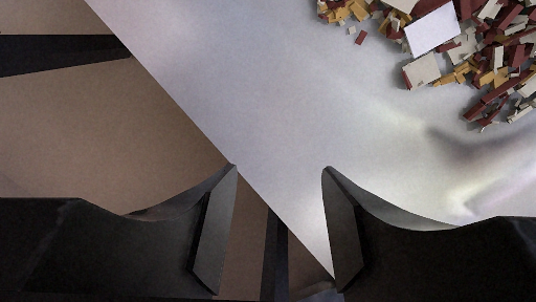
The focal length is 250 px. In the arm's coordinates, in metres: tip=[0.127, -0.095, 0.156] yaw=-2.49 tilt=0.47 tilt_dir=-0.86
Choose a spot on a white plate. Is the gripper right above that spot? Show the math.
White plate: at (418, 39)
Going straight down, the gripper lands at: (281, 113)
Error right in the image ~ 0.101 m
Error up in the image ~ 0.064 m
Image right, in the arm's axes = (cos(yaw), sin(yaw)) = (cos(-2.49), sin(-2.49)) = (-0.795, -0.606)
Image up, in the arm's axes = (-sin(yaw), cos(yaw)) = (0.606, -0.795)
Move = error right * image right + error up * image up = 0.101 * (-0.795, -0.606) + 0.064 * (0.606, -0.795) = (-0.042, -0.112) m
Target = tip + move = (0.127, -0.095) + (-0.042, -0.112) = (0.085, -0.207) m
Distance to move = sqrt((-0.042)**2 + (-0.112)**2) = 0.120 m
Lined up (within 0.02 m)? 0.120 >= 0.02, so no
